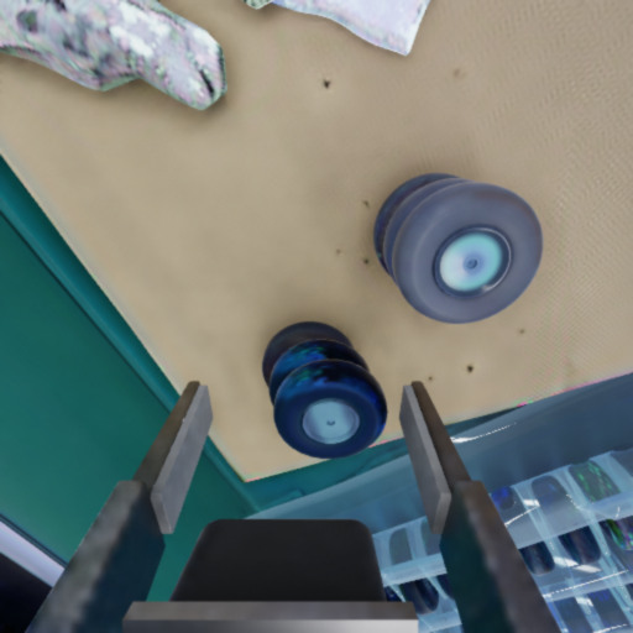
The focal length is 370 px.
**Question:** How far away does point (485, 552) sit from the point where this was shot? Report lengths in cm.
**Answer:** Approx. 8.0 centimeters.

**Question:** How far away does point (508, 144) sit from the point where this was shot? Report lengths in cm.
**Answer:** Approx. 13.3 centimeters.

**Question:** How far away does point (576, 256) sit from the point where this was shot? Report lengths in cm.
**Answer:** Approx. 15.3 centimeters.

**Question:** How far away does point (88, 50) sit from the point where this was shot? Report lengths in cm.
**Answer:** Approx. 10.6 centimeters.

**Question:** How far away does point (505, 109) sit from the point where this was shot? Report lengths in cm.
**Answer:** Approx. 12.8 centimeters.

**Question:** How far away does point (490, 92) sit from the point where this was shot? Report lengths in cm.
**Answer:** Approx. 12.6 centimeters.

